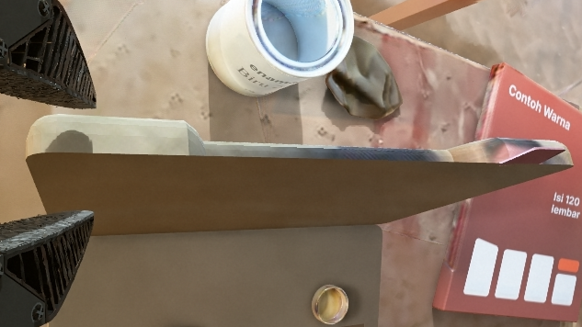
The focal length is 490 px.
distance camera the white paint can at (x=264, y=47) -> approximately 430mm
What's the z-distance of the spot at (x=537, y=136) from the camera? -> approximately 719mm
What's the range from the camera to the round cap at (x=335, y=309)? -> approximately 511mm
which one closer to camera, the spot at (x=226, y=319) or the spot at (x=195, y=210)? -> the spot at (x=195, y=210)
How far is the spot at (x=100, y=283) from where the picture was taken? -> approximately 411mm
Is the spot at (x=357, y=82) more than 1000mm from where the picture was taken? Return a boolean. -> false
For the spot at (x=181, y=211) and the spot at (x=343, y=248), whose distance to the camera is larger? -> the spot at (x=343, y=248)
